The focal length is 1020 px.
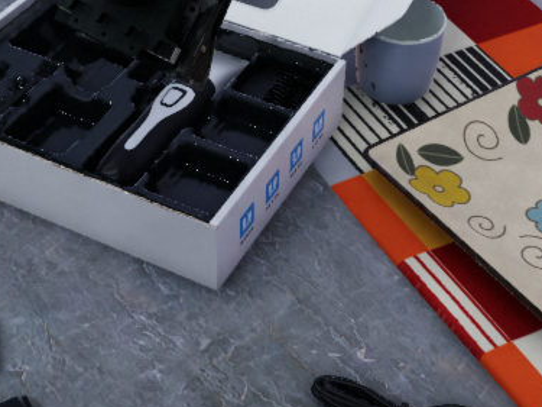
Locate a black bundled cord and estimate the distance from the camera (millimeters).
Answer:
[356,393], 637 millimeters

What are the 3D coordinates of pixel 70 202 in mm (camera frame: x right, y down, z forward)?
(-139, -1, 718)

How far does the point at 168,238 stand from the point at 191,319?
0.06 m

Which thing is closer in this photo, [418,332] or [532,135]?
[418,332]

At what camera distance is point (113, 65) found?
0.83m

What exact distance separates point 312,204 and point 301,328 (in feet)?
0.38

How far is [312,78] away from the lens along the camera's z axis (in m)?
0.80

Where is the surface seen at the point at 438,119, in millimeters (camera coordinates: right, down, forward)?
(131, -66, 797)

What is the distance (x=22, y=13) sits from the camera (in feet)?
2.73

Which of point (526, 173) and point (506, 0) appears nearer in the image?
point (526, 173)

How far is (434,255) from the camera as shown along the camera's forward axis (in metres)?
0.73

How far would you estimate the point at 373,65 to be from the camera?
82.1cm

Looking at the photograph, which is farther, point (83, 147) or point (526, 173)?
point (526, 173)

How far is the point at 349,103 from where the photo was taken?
848mm

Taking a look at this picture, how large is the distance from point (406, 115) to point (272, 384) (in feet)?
0.94

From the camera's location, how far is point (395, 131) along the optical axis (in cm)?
82.5

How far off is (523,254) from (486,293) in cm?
4.4

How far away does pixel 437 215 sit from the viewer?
72.3 centimetres
